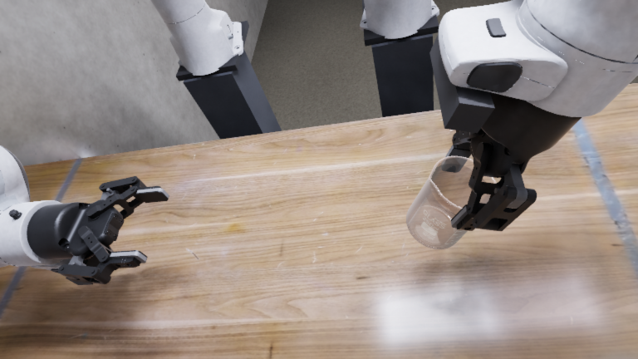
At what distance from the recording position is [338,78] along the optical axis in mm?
2233

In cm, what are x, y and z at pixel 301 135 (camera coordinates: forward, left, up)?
(78.5, 3.5, 9.1)

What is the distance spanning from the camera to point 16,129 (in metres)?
1.00

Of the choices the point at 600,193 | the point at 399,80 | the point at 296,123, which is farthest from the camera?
the point at 296,123

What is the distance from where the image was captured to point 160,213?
29.63 inches

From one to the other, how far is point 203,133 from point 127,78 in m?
0.52

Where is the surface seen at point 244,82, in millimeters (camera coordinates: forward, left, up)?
(1061, 206, 269)

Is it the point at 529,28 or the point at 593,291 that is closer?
the point at 529,28

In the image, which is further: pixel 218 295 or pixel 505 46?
pixel 218 295

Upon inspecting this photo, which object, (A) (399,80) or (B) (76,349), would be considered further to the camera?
(A) (399,80)

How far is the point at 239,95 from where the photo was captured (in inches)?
40.94

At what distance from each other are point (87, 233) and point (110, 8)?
1.21 meters

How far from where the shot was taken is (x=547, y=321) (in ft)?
1.58

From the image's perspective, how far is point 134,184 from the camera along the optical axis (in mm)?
533

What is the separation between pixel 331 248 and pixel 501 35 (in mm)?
429

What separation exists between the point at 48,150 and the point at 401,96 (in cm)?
99.9

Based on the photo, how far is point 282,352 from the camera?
53.8cm

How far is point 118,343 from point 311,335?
319mm

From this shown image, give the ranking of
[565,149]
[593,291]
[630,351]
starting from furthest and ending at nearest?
[565,149] → [593,291] → [630,351]

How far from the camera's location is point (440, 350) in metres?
0.49

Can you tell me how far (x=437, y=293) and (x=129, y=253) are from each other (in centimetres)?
40.6

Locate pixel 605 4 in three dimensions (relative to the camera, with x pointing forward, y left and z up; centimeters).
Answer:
(21.1, -15.8, 9.7)

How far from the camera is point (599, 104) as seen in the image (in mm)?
256
